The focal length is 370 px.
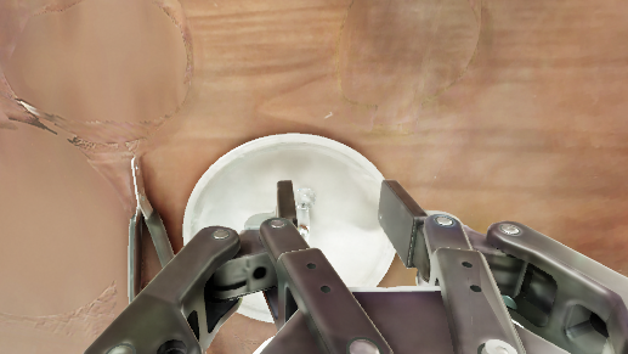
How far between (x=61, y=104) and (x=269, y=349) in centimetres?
28.8

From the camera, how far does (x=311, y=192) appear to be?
315 millimetres

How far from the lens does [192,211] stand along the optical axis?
1.027 feet

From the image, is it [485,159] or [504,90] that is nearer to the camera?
[504,90]

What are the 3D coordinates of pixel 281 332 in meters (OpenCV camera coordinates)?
(-0.008, 0.035, 0.086)

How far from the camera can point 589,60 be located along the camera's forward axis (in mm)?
312

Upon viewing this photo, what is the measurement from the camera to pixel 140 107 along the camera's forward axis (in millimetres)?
282

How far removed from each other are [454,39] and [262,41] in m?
0.147

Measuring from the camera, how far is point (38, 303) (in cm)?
34.1

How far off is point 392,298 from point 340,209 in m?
0.230

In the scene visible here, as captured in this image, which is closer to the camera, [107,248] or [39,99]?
[39,99]

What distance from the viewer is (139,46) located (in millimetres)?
264

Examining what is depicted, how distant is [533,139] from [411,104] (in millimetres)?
111

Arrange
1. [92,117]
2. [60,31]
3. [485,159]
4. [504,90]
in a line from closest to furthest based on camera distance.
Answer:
[60,31] → [92,117] → [504,90] → [485,159]

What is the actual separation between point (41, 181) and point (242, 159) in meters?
0.175

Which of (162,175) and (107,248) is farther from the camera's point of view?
(107,248)

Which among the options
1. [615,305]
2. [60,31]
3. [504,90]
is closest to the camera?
[615,305]

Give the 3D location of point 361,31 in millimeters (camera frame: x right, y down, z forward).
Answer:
(34, -111, 281)

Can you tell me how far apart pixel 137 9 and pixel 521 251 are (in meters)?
0.275

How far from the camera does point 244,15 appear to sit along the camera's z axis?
10.45 inches

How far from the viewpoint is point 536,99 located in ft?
1.049

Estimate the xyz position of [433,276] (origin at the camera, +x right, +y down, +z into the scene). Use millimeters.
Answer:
(32, 28, 111)

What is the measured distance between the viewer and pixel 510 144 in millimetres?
333
